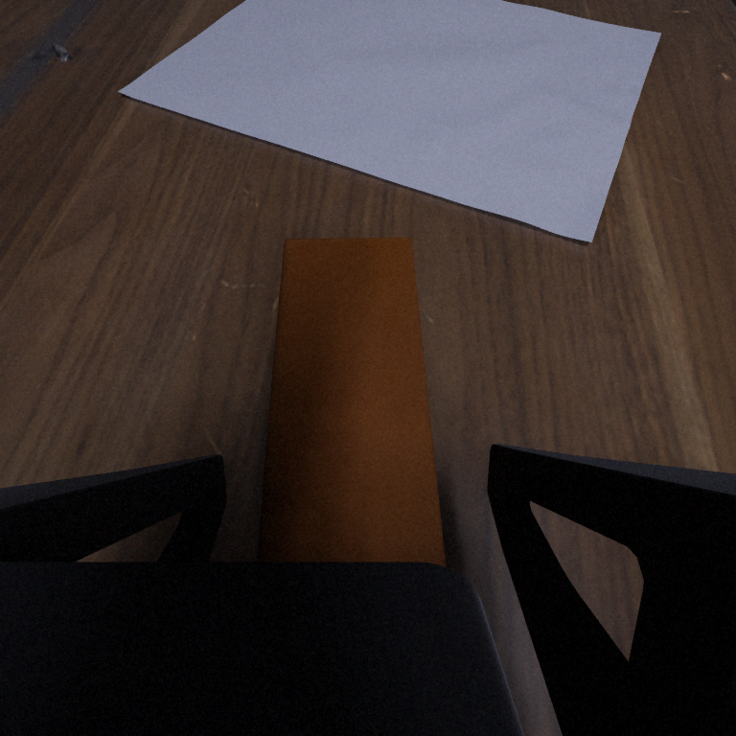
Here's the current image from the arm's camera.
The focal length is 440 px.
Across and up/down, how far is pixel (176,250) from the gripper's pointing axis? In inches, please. Left: 3.3 inches and up: 2.2 inches
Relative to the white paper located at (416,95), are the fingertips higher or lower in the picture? Lower
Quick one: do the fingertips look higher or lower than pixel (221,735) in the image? Higher
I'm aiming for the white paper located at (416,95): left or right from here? Right
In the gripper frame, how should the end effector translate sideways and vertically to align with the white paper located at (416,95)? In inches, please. Right: 1.2 inches and up: 5.7 inches
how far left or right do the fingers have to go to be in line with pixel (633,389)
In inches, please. Right: 4.1 inches
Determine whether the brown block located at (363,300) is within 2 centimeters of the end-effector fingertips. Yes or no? No
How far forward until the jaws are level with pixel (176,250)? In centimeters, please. 10.4 centimeters
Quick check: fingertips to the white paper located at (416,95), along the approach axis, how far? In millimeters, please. 188 millimeters
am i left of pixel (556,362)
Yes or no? Yes
